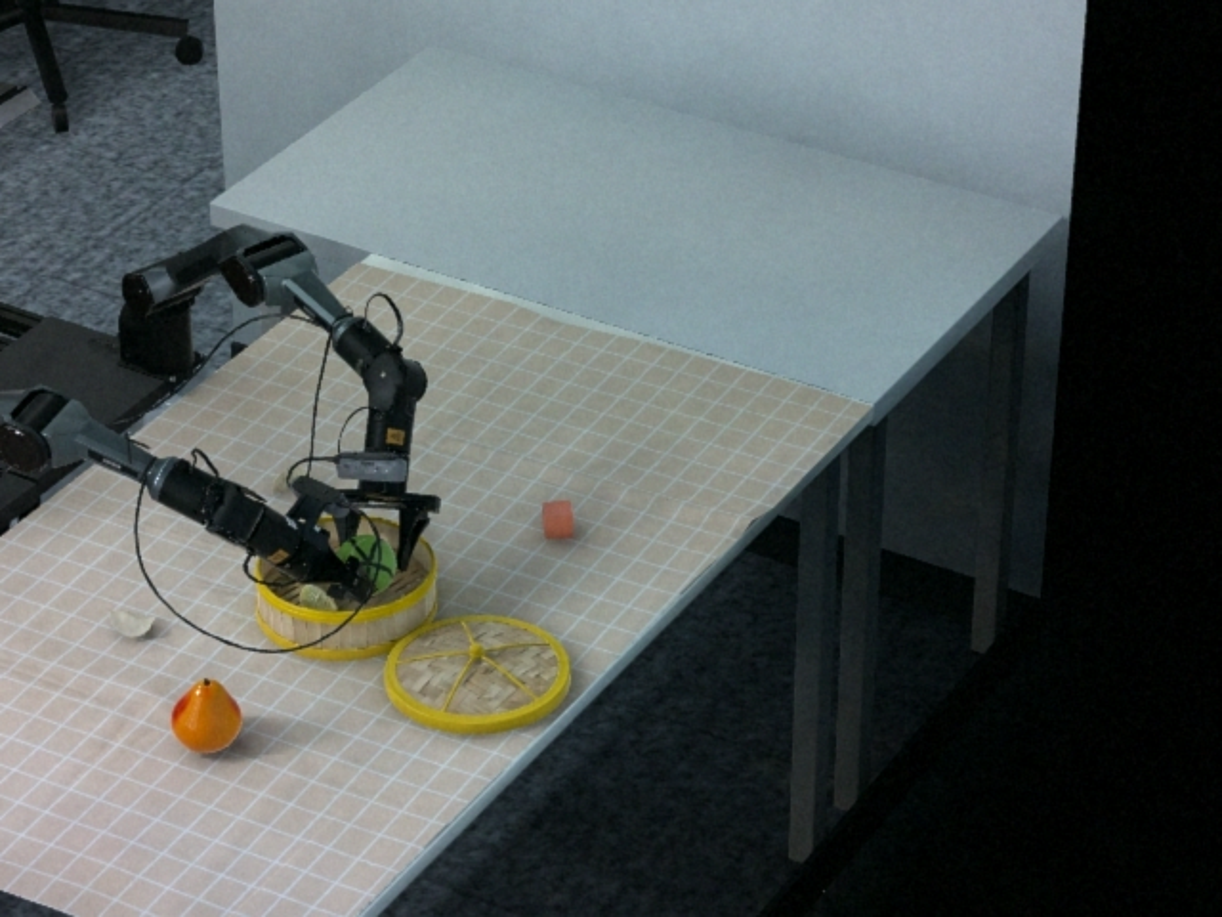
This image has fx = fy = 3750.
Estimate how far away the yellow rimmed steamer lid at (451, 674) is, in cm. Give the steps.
Actual span ≈ 22.0 cm
Edge pixels: (384, 674), (570, 674)
Span in the image = 570 − 384 = 186 px
Depth = focal length × actual span ÷ span in the image = 3750 × 22.0 ÷ 186 = 443.5 cm
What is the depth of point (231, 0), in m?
6.031
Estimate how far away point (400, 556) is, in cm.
451.9
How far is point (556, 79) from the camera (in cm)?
575.5
